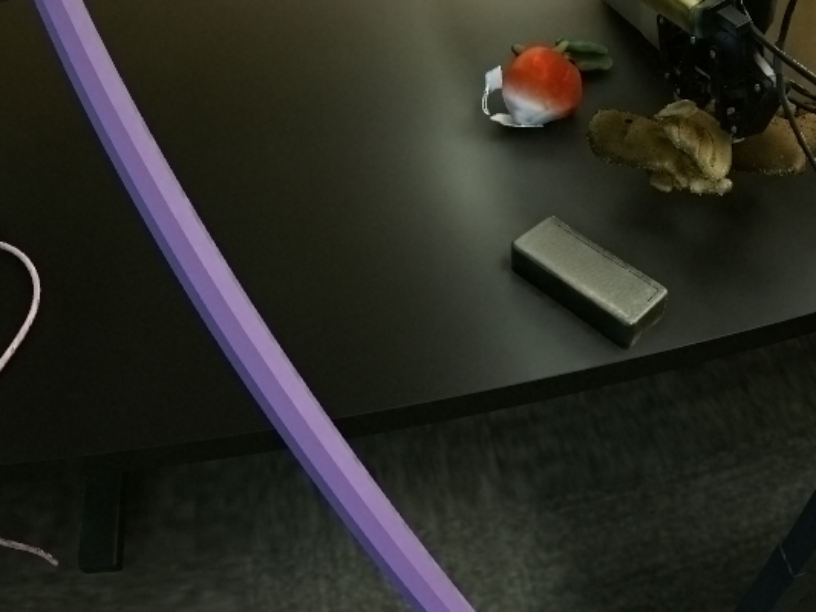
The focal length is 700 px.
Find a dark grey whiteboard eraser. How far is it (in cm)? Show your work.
Location: (593, 286)
Endpoints: (523, 233), (653, 325)
Span in pixels = sqrt((653 - 523)^2 + (325 - 233)^2) = 159 px
True span ≈ 12.9 cm
Depth = focal length * true span / span in pixels = 700 * 12.9 / 159 = 56.8 cm
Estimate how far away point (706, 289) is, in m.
0.557
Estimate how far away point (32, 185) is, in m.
0.728
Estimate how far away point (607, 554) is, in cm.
110.1
